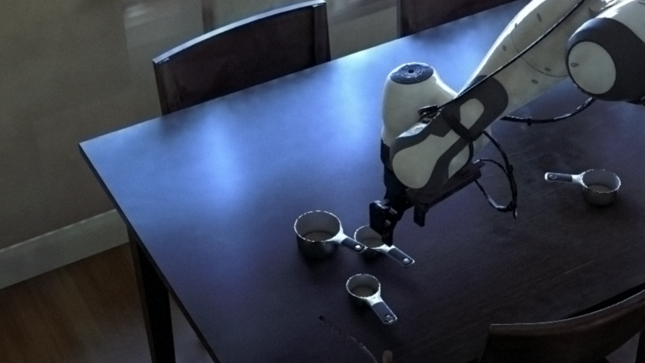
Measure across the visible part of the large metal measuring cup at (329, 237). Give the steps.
True size: about 8.3 cm
Edges: (328, 212), (331, 254)
Size in pixels = sqrt((331 - 328)^2 + (254 - 212)^2) = 42 px
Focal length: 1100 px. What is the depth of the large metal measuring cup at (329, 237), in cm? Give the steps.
Distance from the camera = focal length * true size / size in pixels = 1100 * 8.3 / 42 = 217.4 cm
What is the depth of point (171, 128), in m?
2.398
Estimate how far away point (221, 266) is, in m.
2.041
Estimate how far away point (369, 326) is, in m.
1.899
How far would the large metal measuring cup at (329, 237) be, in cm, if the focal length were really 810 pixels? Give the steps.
Distance from the camera = focal length * true size / size in pixels = 810 * 8.3 / 42 = 160.1 cm
